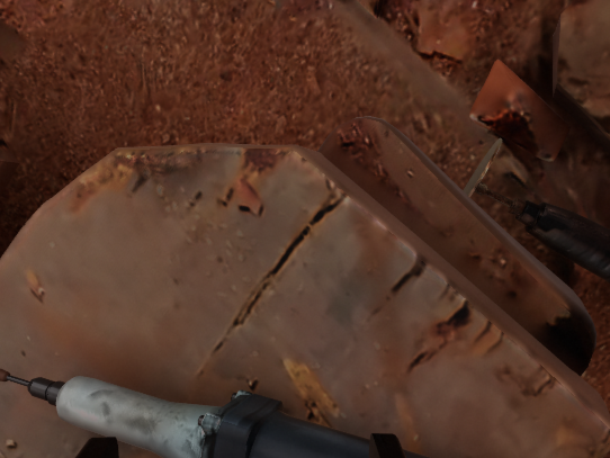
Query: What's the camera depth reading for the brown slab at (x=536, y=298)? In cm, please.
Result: 39.5
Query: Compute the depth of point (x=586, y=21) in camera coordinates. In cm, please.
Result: 52.5
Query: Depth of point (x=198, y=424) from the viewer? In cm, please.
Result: 33.9
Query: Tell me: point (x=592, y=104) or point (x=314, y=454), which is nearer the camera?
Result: point (x=314, y=454)
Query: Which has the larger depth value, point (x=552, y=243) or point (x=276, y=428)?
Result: point (x=552, y=243)
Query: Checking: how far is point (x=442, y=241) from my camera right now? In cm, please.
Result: 41.0
